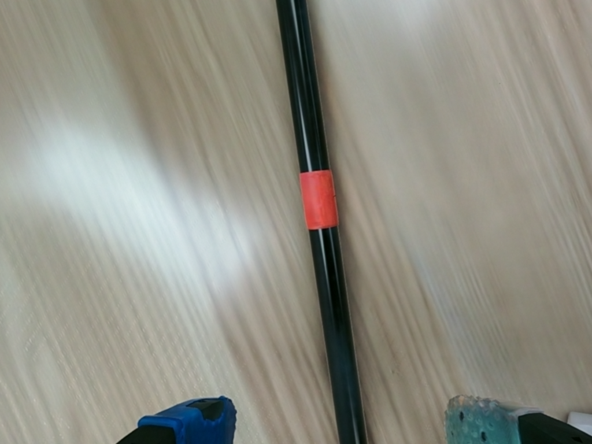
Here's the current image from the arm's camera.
**Question:** Up or down, in the image from the gripper's camera, to point the fingers at the black rod located at (328, 247)?
**Answer:** Up

**Question:** how far till the fingertips are even with pixel (531, 231)
**Answer:** Around 24 millimetres

**Question:** Robot, how far are your fingertips from pixel (37, 400)?
**Answer:** Around 138 millimetres

**Question:** Measured only along the gripper's pointing direction, how far away from the fingertips is the black rod located at (328, 247)?
**Answer:** Around 20 millimetres

